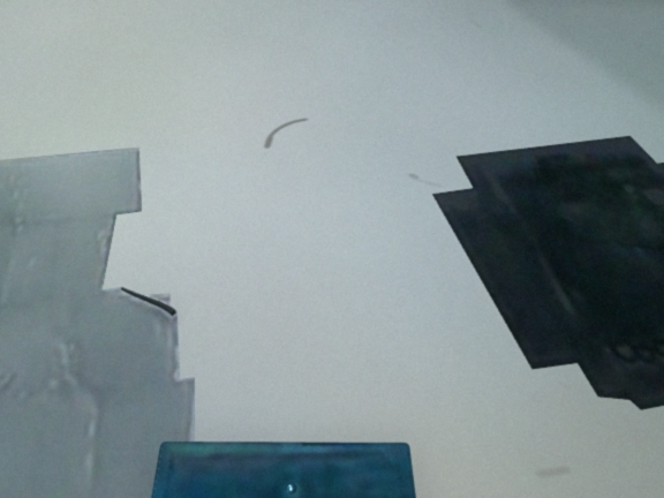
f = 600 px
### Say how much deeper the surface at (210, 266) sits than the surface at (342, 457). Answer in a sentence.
I'd say 11.6 cm.

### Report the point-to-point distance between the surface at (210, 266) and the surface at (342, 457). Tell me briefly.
About 13.4 cm.

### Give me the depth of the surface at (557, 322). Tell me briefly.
Roughly 24.2 cm from the viewpoint.

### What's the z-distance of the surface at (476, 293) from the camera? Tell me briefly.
Close to 25.1 cm.

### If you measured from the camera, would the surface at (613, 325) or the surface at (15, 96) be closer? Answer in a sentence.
The surface at (613, 325) is closest.

